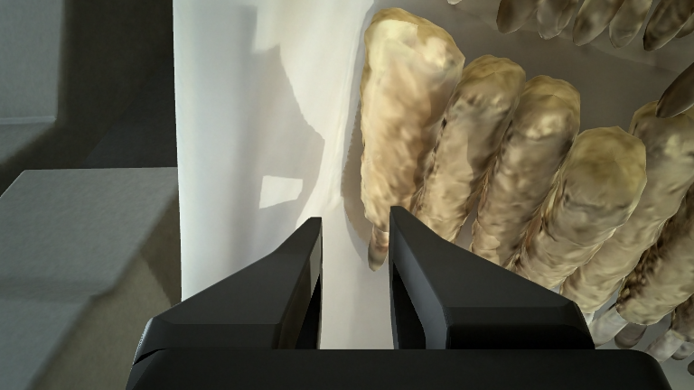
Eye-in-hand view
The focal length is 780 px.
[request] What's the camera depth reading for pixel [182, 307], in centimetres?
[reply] 11.3
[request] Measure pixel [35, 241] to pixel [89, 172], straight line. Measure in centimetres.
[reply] 6.8
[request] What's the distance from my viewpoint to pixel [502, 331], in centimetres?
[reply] 10.2
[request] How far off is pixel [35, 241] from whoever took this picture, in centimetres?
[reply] 49.9
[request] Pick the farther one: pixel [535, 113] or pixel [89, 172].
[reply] pixel [89, 172]
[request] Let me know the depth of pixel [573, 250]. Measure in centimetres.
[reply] 18.0
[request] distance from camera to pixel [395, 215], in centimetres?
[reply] 16.6
